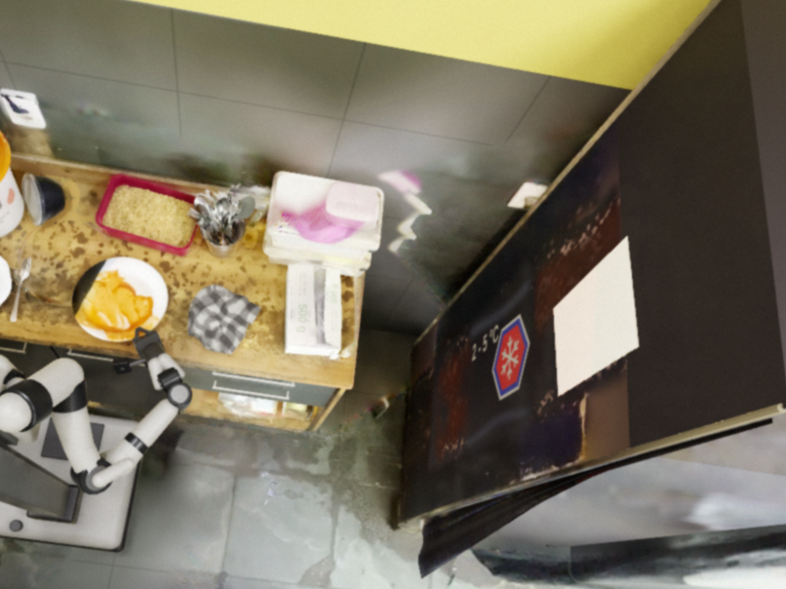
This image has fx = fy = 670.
What is the Euclidean distance between the drawer near (x=217, y=387) and the white cardboard box near (x=309, y=318)?
A) 0.59 meters
B) 0.40 meters
C) 1.30 meters
D) 0.88 meters
Answer:
B) 0.40 meters
What would a ruler say the white cardboard box near (x=309, y=318) is, lengthwise?
A) 0.26 meters
B) 0.14 meters
Answer:
A) 0.26 meters
Depth comparison between the drawer near (x=217, y=387) and the container near (x=291, y=226): which is farther?
A) the drawer
B) the container
Answer:
A) the drawer
How far is the plate near (x=131, y=281) from the container near (x=291, y=226)?
A) 0.50 meters
B) 0.89 meters
Answer:
A) 0.50 meters
For a 0.3 meters opening, is the white cardboard box near (x=309, y=318) narrow enough?
A) No
B) Yes
Answer:
B) Yes
Width across the plate near (x=131, y=281), please.
A) 0.26 meters
B) 0.15 meters
C) 0.45 meters
Answer:
A) 0.26 meters
